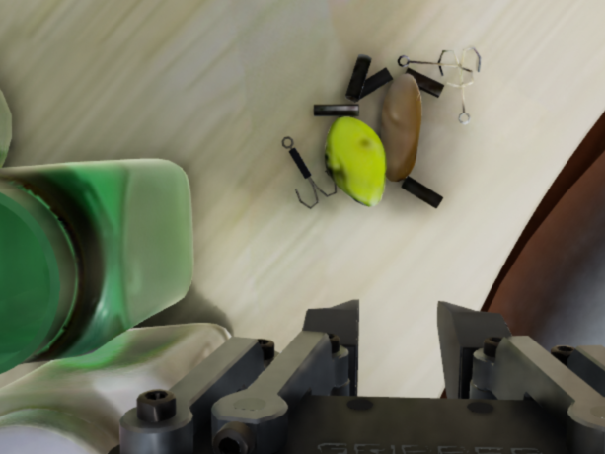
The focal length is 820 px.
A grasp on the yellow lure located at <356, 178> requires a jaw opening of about twenty-three millimetres.
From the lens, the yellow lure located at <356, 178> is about two hundred ninety-one millimetres away.
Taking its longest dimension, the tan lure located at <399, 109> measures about thirty-nine millimetres.
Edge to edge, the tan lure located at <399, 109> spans fourteen millimetres.
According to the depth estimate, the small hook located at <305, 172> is two hundred ninety-nine millimetres from the camera.
